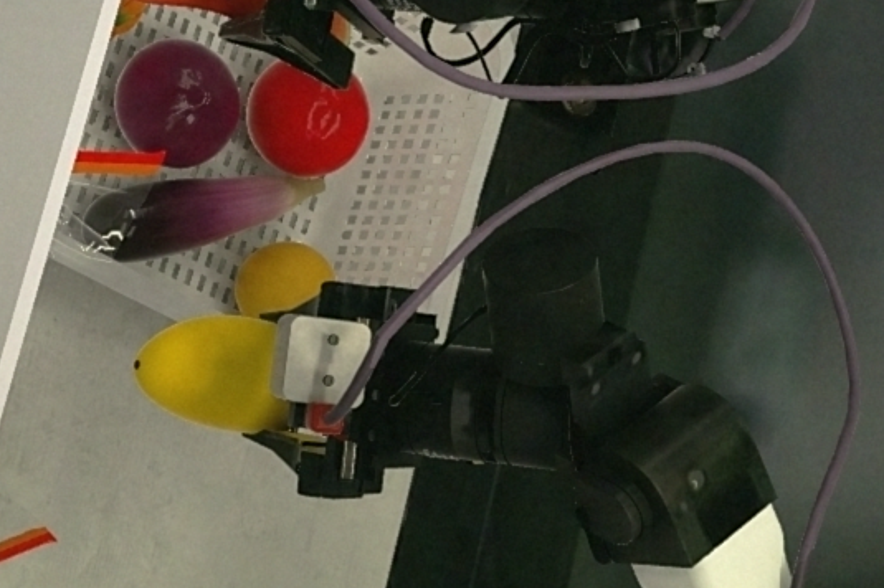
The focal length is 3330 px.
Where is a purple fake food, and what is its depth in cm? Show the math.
Pixel: (171, 86)
Edges: (176, 38), (176, 168)
Span in the image = 168 - 38 = 130 px
Physical span ≈ 7.7 cm
Distance from the camera = focal length × physical span / span in the image = 3330 × 7.7 / 130 = 197.2 cm
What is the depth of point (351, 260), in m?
2.06
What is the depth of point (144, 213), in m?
1.96
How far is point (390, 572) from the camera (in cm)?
211.0
